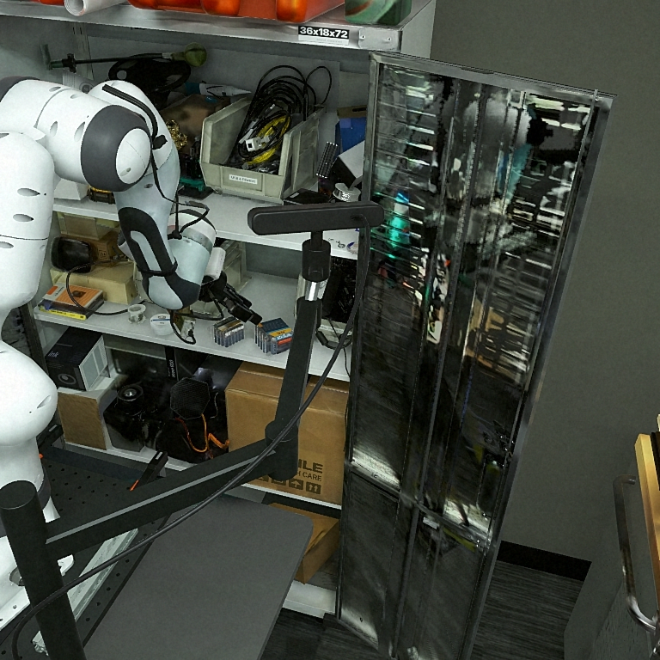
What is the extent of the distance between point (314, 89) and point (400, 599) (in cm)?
129.1

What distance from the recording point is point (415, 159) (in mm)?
1165

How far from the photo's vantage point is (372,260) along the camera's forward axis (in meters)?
1.32

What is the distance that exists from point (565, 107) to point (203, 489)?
74.0 centimetres

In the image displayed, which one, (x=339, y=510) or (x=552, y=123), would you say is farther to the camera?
(x=339, y=510)

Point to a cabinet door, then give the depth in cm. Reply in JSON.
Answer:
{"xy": [418, 546], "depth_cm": 161.9}

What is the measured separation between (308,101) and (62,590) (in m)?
1.26

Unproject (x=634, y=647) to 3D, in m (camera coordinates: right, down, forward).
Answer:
(0.613, 0.639, 1.359)

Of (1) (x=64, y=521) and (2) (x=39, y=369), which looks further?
(2) (x=39, y=369)

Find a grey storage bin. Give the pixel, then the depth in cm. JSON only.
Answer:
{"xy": [251, 183], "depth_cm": 149.6}

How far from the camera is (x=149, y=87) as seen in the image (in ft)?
5.04

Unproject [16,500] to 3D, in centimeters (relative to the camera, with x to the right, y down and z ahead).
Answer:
(-25.5, 13.9, 55.0)

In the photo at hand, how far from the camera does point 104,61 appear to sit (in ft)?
5.28

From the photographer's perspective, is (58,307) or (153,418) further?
(153,418)

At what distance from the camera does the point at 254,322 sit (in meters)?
1.44

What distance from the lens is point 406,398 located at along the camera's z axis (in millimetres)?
1429

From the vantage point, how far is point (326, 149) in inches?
60.18

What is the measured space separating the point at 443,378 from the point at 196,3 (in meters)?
0.81

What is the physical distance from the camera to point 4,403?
0.76 meters
